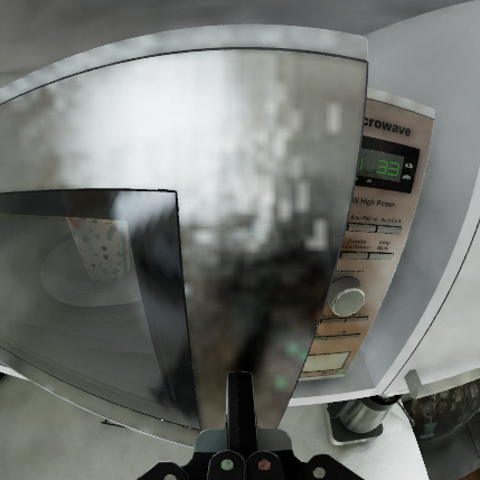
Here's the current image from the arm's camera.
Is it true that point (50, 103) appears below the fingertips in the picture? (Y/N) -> N.
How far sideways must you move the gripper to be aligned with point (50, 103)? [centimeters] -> 6.5 centimeters left.
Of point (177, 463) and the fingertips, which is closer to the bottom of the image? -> Point (177, 463).
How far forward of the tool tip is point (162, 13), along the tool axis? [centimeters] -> About 24.7 centimeters.
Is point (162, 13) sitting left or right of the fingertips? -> Left.
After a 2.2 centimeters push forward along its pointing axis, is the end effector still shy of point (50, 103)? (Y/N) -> N.
